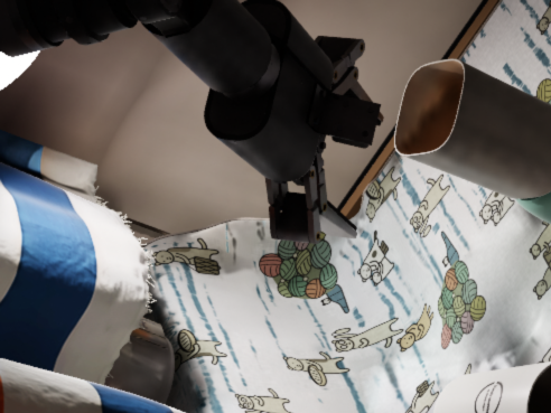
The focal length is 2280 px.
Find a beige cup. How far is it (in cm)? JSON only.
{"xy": [449, 97], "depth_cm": 163.3}
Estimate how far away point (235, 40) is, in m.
1.302
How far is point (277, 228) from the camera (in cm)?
146.5
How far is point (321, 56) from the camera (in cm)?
142.2
